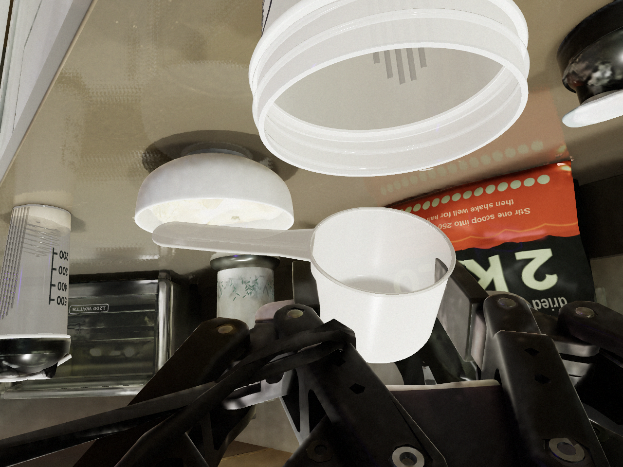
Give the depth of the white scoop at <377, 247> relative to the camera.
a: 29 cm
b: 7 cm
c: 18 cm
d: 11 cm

c

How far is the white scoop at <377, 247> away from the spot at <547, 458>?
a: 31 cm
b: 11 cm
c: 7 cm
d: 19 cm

b

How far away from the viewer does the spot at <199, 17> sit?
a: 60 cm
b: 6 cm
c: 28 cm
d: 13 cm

c

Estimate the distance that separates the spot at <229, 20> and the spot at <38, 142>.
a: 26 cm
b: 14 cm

a

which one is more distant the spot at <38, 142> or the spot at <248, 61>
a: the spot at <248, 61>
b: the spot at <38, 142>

b

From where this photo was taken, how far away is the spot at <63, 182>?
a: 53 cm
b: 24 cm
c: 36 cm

a

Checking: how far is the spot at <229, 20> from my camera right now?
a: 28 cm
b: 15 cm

a

